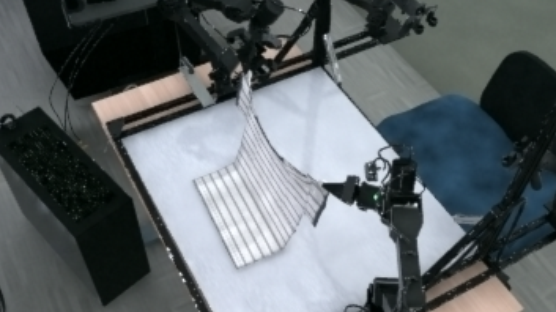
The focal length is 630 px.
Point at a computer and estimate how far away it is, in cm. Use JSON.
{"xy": [57, 196], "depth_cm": 210.3}
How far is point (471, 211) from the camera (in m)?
2.106
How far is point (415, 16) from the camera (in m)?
2.063
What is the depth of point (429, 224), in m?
1.790
